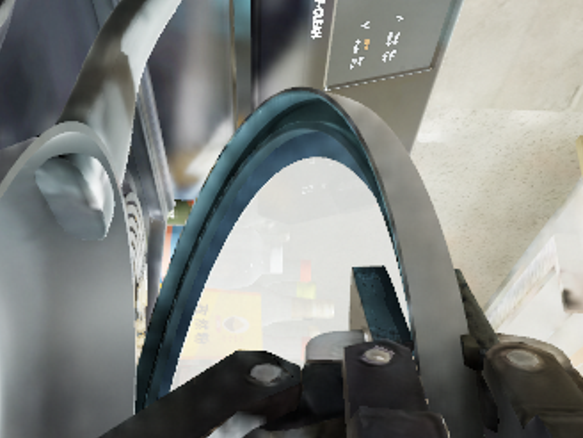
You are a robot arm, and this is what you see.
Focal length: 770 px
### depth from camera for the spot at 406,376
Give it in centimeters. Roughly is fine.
approx. 12 cm

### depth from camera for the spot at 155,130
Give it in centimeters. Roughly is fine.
approx. 75 cm

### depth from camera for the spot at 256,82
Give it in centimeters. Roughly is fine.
approx. 68 cm

